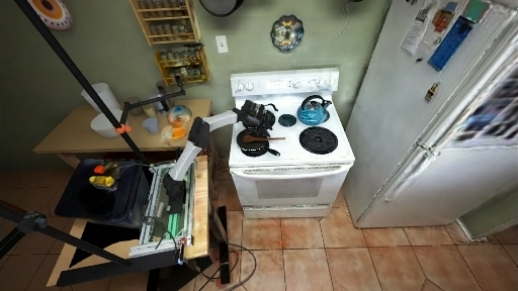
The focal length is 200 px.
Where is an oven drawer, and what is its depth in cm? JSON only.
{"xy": [288, 210], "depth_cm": 174.7}
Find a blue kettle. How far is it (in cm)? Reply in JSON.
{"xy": [301, 112], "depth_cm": 136.2}
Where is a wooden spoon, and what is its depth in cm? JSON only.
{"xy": [250, 138], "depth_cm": 130.6}
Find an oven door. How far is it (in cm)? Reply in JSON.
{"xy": [248, 182], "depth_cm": 138.7}
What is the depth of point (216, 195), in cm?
205.7
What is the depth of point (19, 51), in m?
1.41
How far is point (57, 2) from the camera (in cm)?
118.1
